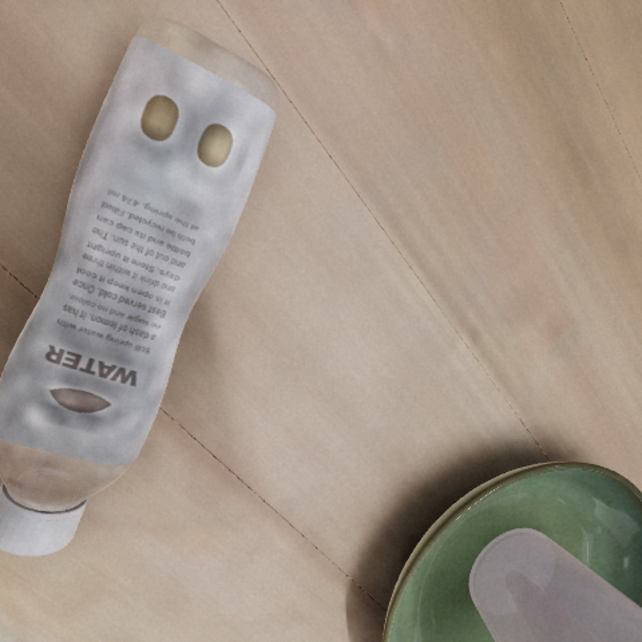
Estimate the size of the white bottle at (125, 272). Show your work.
True span ≈ 18.5 cm
Opposite edges: (32, 508), (217, 44)
Span in the image = √((217 − 32)² + (508 − 44)²) = 500 px
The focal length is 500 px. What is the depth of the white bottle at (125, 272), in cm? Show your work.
Distance = focal length × true span / span in the image = 500 × 18.5 / 500 = 18.5 cm
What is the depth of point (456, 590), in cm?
32.5
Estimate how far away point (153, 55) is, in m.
0.17
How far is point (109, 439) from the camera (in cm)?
18.9
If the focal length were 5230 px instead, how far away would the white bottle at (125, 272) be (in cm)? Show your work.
Distance = focal length × true span / span in the image = 5230 × 18.5 / 500 = 193.5 cm
